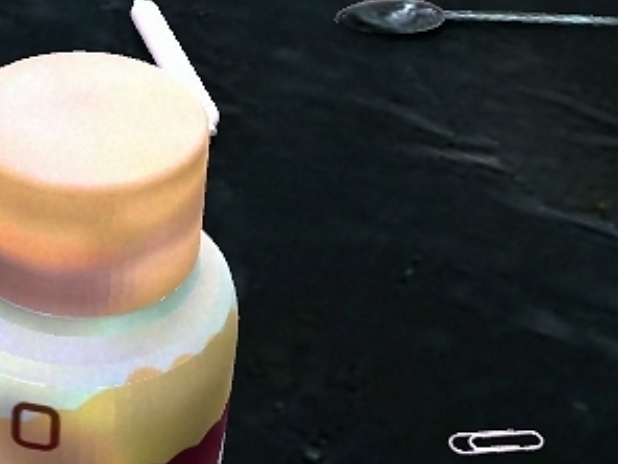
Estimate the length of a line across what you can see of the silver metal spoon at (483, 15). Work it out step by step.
Physical size ≈ 10.6 cm
Endpoints: (336, 15), (577, 15)
Apparent size = 577 - 336 = 241 px
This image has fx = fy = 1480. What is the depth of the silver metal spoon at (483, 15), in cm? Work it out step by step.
Distance = focal length * physical size / apparent size = 1480 * 10.6 / 241 = 65.1 cm
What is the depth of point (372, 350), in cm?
45.2
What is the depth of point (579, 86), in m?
0.59
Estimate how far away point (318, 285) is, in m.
0.47
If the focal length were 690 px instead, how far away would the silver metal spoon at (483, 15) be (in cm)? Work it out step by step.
Distance = focal length * physical size / apparent size = 690 * 10.6 / 241 = 30.3 cm
